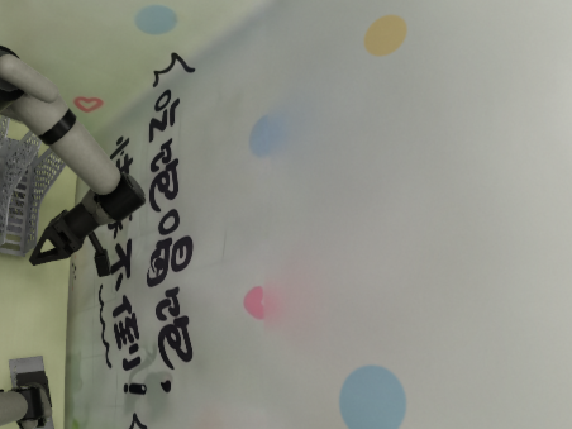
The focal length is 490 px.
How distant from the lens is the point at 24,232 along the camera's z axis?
3.545 ft

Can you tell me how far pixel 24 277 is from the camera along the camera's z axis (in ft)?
3.481

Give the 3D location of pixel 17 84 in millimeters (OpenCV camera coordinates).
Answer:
(-347, -180, 563)

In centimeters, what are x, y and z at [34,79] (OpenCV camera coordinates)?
(-32.8, -18.8, 57.8)

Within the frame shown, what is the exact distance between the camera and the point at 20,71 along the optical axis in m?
0.555

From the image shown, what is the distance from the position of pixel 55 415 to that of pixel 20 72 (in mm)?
847

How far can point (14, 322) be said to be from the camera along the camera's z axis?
1.008 metres

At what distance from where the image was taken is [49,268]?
3.682 ft

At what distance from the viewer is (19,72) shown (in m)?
0.554

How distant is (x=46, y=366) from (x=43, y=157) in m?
0.518

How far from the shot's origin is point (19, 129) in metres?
1.153

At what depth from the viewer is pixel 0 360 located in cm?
95.3

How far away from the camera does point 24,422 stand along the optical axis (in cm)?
72.7

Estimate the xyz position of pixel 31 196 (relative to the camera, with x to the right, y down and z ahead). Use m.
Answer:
(-0.628, -0.052, 1.101)
